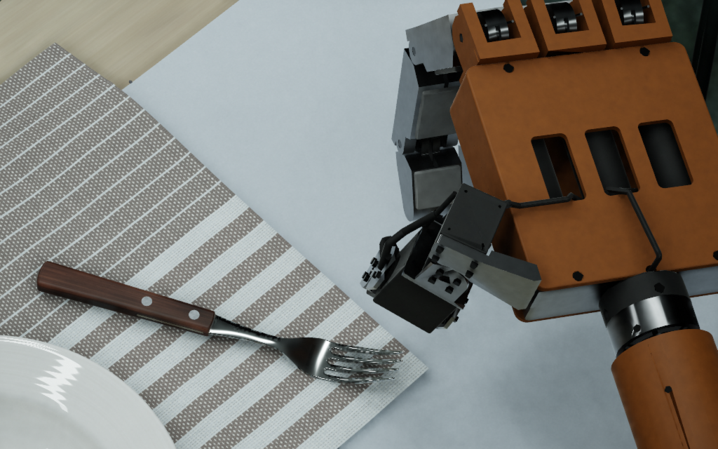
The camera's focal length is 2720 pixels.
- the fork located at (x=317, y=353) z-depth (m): 1.47
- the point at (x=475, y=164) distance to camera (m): 1.32
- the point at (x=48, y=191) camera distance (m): 1.51
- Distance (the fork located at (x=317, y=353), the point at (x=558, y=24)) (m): 0.25
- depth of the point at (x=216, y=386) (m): 1.46
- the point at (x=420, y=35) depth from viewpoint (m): 1.38
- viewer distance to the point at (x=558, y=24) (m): 1.34
